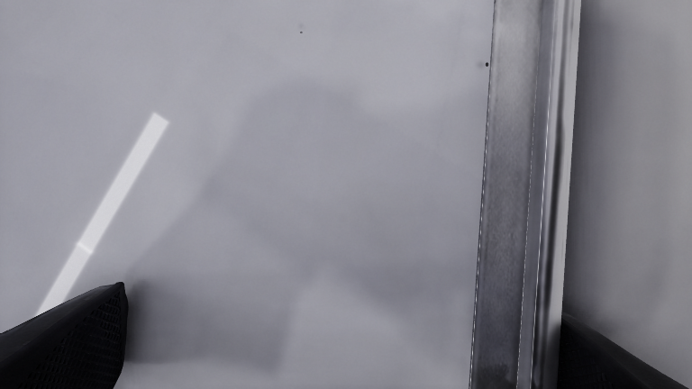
Prompt: What's the depth of pixel (95, 191) in this frame? [inches] Round it.
Response: approx. 5 in

Prompt: What depth would a depth sensor at the camera report for pixel (48, 303)? [inches] Round it.
Response: approx. 5 in

Prompt: I want to know how far pixel (240, 246) is from pixel (310, 75). [inches] Round it.
Response: approx. 2 in

Prompt: How far apart, point to point, are pixel (580, 340) and pixel (95, 191)? [inches] Round it.
Response: approx. 5 in

